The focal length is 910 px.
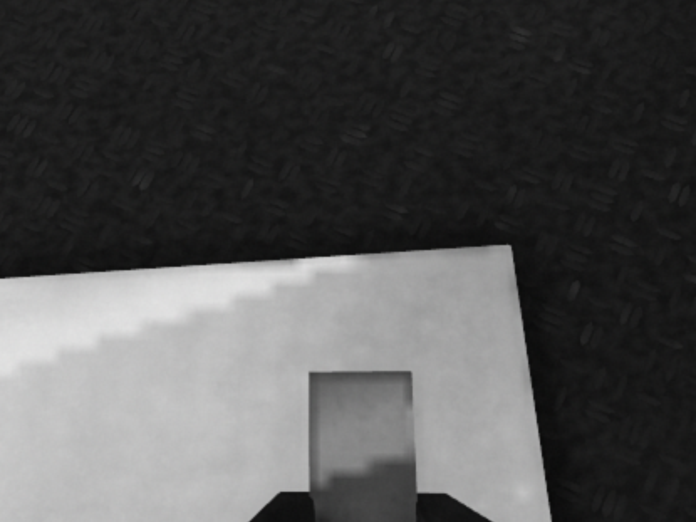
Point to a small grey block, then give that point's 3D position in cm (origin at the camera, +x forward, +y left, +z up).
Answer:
[366,432], at (10.5, -0.2, -2.0)

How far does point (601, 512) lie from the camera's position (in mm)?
183

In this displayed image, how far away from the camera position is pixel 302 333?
0.193 metres

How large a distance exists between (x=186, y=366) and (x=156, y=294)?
0.019 meters

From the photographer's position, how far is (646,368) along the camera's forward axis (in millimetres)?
198

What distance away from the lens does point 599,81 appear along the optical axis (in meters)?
0.233

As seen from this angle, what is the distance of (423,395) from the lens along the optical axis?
0.614 ft

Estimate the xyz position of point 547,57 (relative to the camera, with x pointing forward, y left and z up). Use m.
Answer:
(0.236, -0.048, 0.047)

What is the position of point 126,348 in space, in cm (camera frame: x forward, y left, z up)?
(19.1, 4.8, -1.9)

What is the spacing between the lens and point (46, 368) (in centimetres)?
18.9

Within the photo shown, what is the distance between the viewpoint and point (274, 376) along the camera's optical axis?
18.8 centimetres

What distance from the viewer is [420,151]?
223 millimetres

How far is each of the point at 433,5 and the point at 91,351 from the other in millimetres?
123
